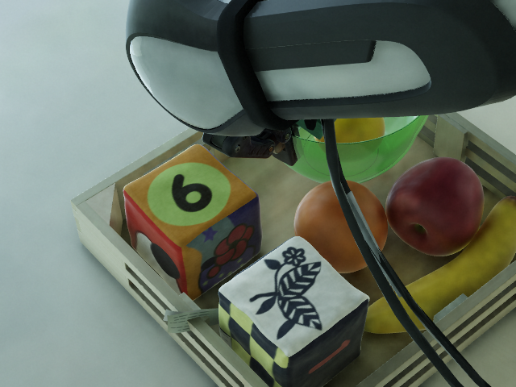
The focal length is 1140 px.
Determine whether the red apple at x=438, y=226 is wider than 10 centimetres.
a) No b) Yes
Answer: a)
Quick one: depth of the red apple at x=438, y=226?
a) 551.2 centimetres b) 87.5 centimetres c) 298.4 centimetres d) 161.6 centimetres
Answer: b)
